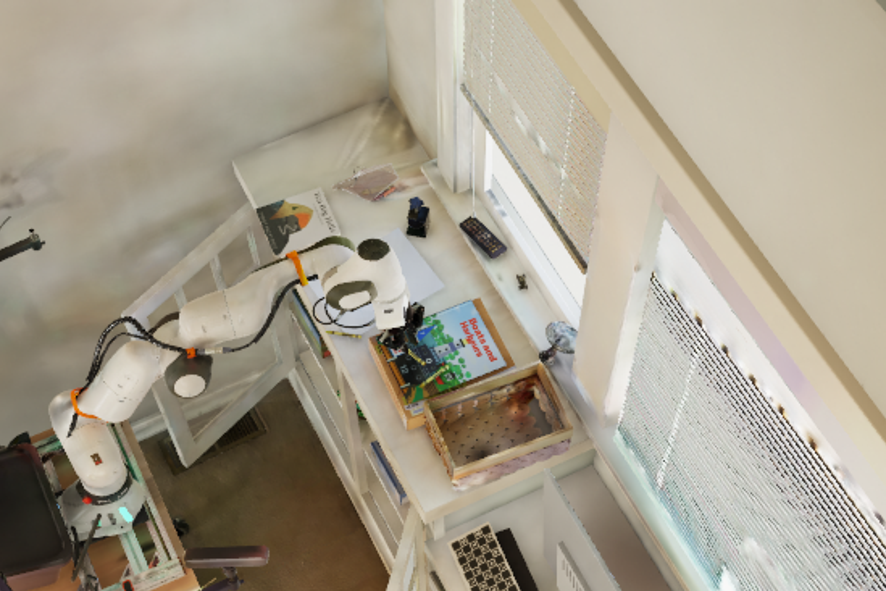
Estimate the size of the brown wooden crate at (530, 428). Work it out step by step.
True span ≈ 30.7 cm
Edge pixels: (436, 448), (561, 402)
Apparent span = √((561 − 436)² + (448 − 402)²) = 133 px
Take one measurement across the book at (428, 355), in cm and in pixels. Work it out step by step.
True span ≈ 25.3 cm
Edge pixels: (392, 370), (488, 332)
Apparent span = √((488 − 392)² + (370 − 332)²) = 103 px
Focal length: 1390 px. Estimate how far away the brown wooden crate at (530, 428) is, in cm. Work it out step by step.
Distance = focal length × true span ÷ apparent span = 1390 × 30.7 ÷ 133 = 320.8 cm
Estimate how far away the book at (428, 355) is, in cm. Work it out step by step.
Distance = focal length × true span ÷ apparent span = 1390 × 25.3 ÷ 103 = 341.4 cm
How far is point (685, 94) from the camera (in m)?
2.213
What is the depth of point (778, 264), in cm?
216.2
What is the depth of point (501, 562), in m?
3.325
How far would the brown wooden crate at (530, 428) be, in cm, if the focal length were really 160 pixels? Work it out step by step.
Distance = focal length × true span ÷ apparent span = 160 × 30.7 ÷ 133 = 36.9 cm
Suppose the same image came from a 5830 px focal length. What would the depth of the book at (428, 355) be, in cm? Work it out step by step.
Distance = focal length × true span ÷ apparent span = 5830 × 25.3 ÷ 103 = 1432.0 cm
